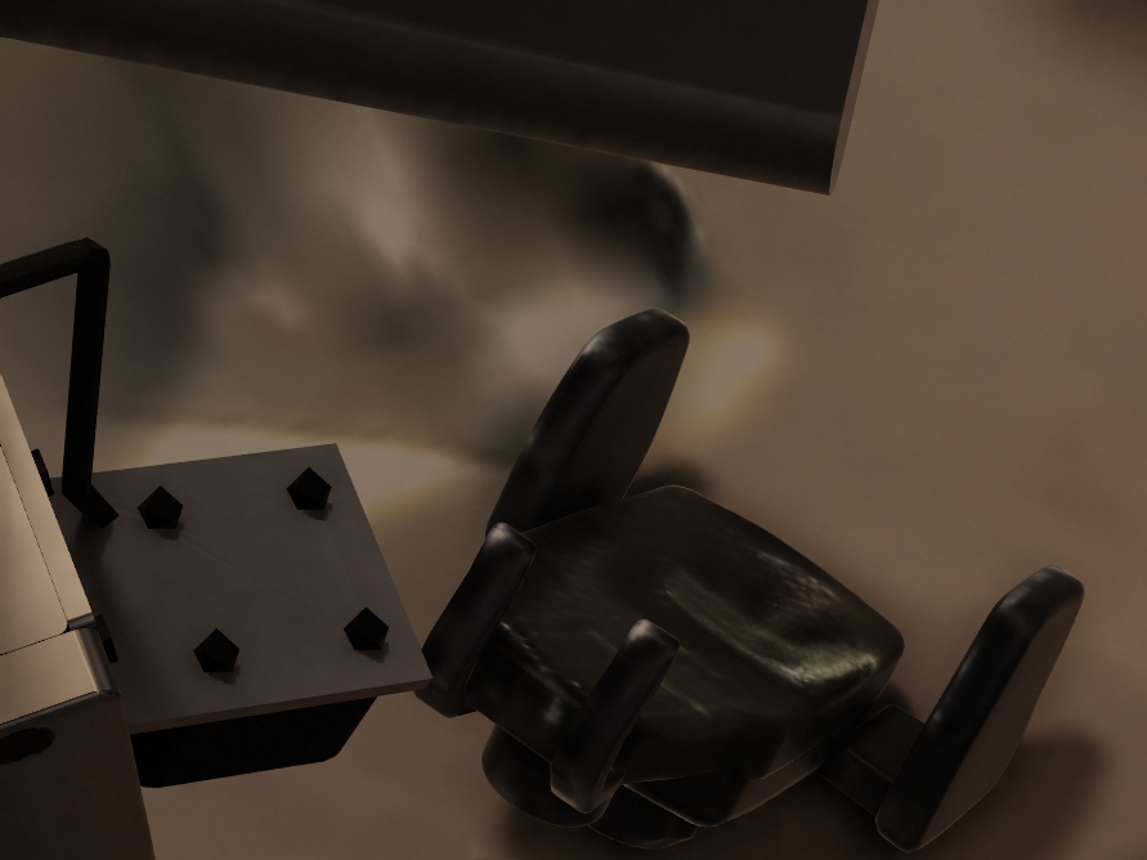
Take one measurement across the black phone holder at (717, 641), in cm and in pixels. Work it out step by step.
Real size ≈ 7.8 cm
Endpoints: (498, 499), (971, 806)
Size in pixels = √((971 - 498)² + (806 - 499)²) = 564 px
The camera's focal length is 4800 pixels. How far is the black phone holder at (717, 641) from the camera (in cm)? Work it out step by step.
Depth = focal length × real size / size in pixels = 4800 × 7.8 / 564 = 66.4 cm
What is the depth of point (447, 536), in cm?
68.5
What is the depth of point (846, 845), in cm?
66.6
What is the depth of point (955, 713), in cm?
63.8
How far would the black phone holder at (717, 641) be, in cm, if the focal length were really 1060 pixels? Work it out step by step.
Depth = focal length × real size / size in pixels = 1060 × 7.8 / 564 = 14.7 cm
